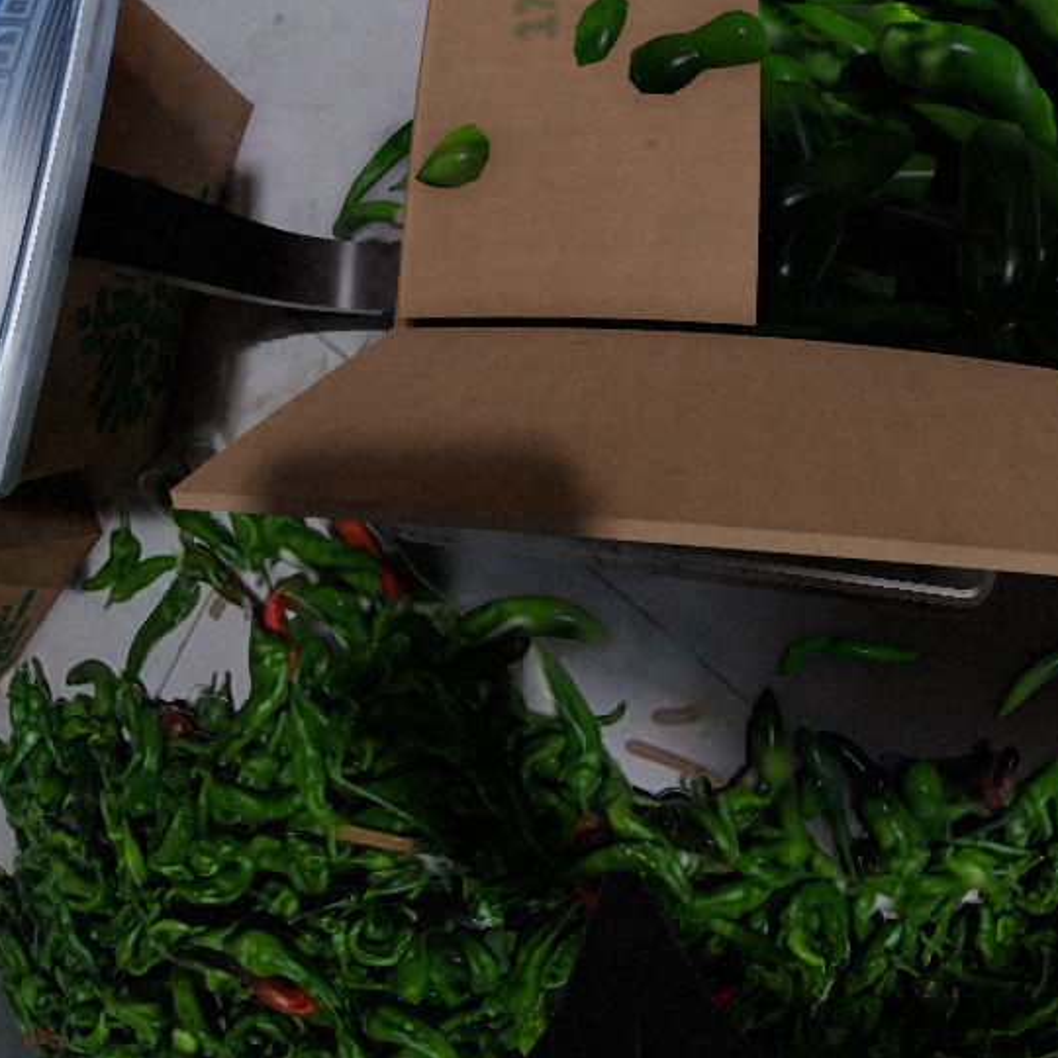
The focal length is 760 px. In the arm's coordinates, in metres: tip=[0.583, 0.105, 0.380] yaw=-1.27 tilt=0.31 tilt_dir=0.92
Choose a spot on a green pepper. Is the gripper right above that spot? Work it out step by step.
Green pepper: at (1051, 667)
Spot straight below the gripper: (699, 567)
Error right in the picture: about 0.236 m
Error up in the picture: about -0.072 m
Picture right, in the arm's axes = (cos(yaw), sin(yaw)) = (cos(-1.27), sin(-1.27)) = (0.296, -0.955)
Picture up, in the arm's axes = (-sin(yaw), cos(yaw)) = (0.955, 0.296)
Move = error right * picture right + error up * picture up = 0.236 * (0.296, -0.955) + (-0.072) * (0.955, 0.296) = (0.001, -0.247) m
Goal = tip + move = (0.583, 0.105) + (0.001, -0.247) = (0.584, -0.142) m
Distance to move = sqrt(0.001^2 + (-0.247)^2) = 0.247 m
Lined up (within 0.02 m)? 0.247 >= 0.02, so no
